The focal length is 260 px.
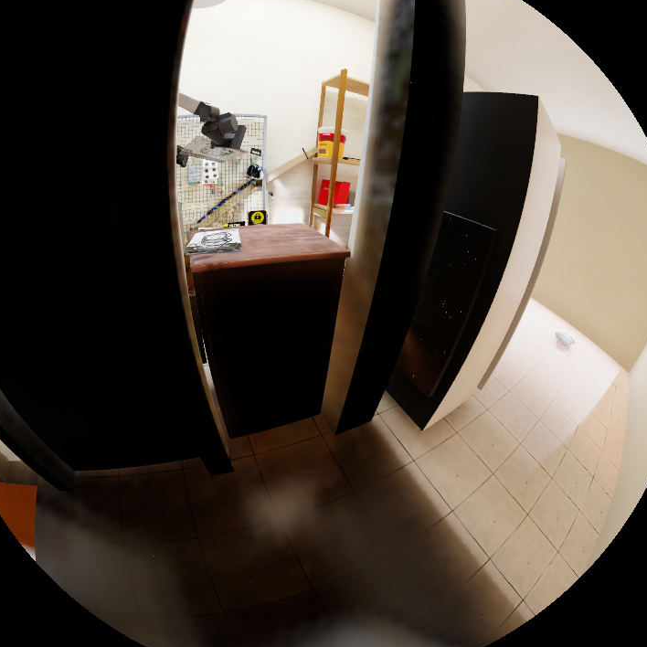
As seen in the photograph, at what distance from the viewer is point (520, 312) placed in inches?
42.36

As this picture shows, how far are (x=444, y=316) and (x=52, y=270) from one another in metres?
1.236

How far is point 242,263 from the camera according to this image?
0.664m

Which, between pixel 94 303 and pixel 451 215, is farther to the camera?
pixel 451 215

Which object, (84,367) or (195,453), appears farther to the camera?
(195,453)

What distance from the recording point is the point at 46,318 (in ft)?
1.283

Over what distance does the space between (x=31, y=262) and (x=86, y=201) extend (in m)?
0.224

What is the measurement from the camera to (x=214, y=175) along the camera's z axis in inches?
52.56

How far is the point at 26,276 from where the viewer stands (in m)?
0.314

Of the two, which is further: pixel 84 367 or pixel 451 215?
pixel 451 215

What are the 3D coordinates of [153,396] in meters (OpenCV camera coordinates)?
(-0.544, 0.241, 0.687)

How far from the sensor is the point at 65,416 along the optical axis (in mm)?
542

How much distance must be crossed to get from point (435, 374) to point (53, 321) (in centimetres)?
133.0

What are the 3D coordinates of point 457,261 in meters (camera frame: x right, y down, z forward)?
(0.474, -0.212, 0.810)

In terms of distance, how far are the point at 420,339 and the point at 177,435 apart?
1.069 meters

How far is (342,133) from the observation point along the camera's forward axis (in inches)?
54.93

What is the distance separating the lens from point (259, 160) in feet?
4.653

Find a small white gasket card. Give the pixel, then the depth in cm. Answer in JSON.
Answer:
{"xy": [225, 240], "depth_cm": 74.9}
